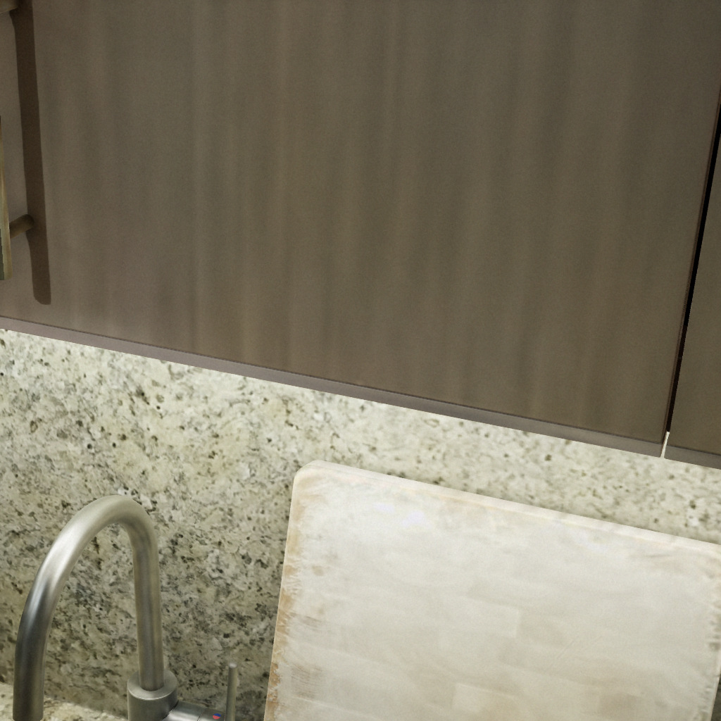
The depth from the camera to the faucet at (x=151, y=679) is 1.23 m.
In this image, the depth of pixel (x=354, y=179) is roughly 0.69 m.
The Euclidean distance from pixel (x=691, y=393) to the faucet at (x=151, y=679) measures 0.72 m.
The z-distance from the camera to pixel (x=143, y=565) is 1.17 m.
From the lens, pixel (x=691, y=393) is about 0.68 m away.
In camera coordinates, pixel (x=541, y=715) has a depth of 1.08 m.
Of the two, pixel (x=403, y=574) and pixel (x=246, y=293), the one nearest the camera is pixel (x=246, y=293).
